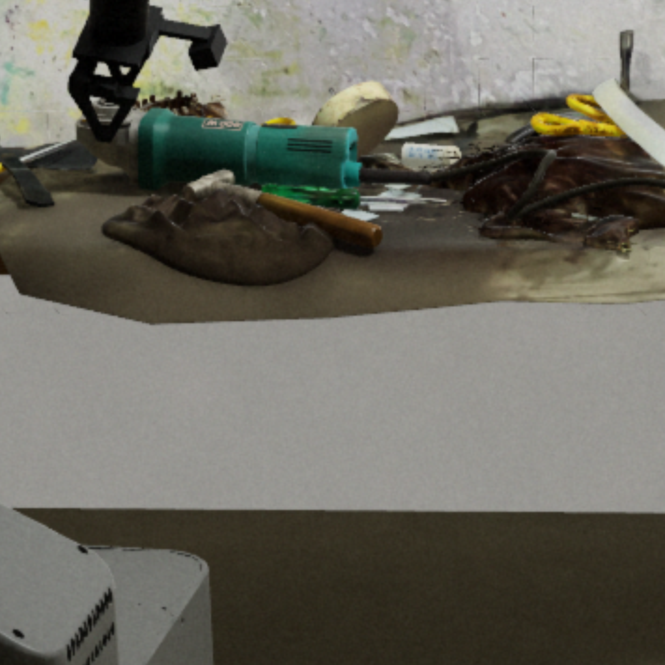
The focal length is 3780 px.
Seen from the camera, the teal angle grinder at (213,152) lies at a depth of 3.90 m.
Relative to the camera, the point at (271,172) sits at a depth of 3.89 m.
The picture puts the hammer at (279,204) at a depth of 3.78 m.
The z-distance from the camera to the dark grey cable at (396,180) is 3.88 m.
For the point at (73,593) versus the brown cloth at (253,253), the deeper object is the brown cloth at (253,253).
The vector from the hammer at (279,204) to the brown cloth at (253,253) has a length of 0.08 m.
